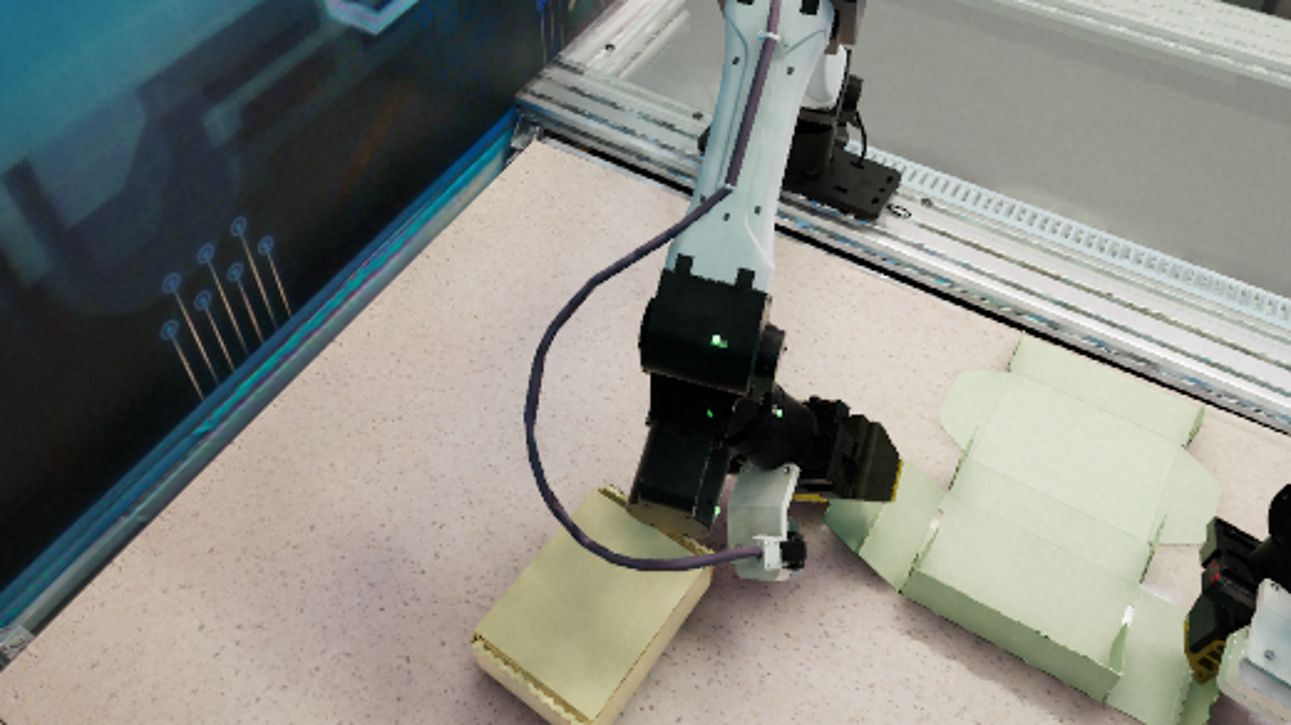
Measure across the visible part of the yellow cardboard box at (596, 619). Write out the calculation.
Actual size: about 11.1 cm
Edges: (524, 569), (655, 661)
Size in the image = sqrt((655 - 524)^2 + (661 - 569)^2) = 160 px
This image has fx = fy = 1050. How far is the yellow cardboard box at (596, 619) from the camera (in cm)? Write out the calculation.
Distance from the camera = focal length * actual size / size in the image = 1050 * 11.1 / 160 = 72.8 cm
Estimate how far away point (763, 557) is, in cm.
68.7
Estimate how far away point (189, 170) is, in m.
0.794
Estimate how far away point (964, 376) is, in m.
0.898
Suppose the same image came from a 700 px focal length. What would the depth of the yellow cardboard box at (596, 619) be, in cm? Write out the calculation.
Distance from the camera = focal length * actual size / size in the image = 700 * 11.1 / 160 = 48.6 cm
